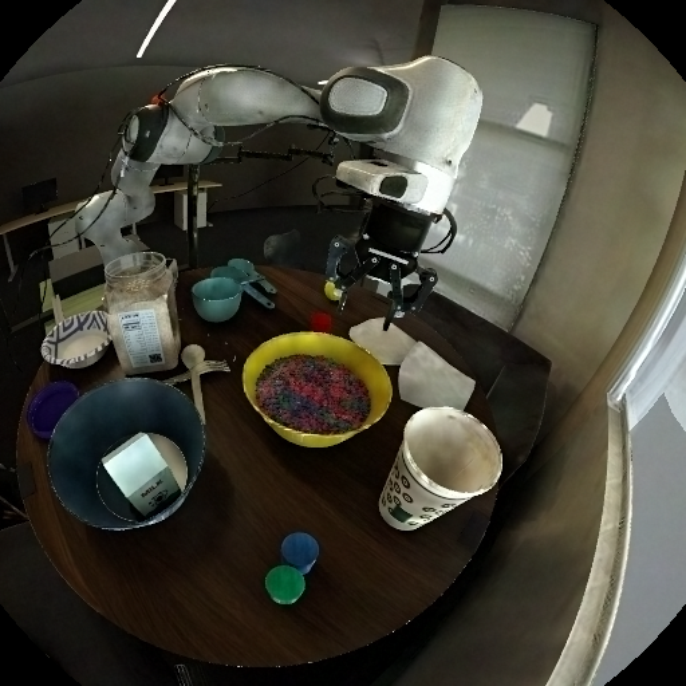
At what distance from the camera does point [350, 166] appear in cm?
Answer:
25.8 cm
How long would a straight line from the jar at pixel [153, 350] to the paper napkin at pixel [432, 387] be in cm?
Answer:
42.0 cm
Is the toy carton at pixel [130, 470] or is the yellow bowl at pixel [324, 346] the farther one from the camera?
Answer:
The yellow bowl
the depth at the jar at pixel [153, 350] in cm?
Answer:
34.7 cm
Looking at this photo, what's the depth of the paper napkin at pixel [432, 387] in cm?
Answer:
45.8 cm
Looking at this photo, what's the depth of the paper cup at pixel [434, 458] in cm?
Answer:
28.2 cm
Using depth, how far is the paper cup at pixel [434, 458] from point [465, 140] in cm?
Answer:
33.5 cm
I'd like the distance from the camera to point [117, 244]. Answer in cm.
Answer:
58.3 cm
